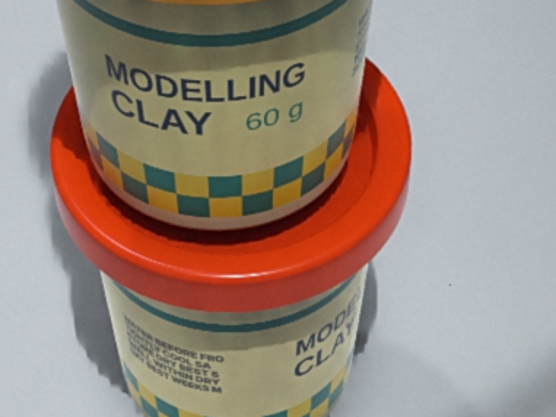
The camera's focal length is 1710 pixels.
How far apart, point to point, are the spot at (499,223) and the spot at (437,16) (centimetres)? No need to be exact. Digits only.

5

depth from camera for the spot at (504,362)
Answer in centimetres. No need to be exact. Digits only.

28

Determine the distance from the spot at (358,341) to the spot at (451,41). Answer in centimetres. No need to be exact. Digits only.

7

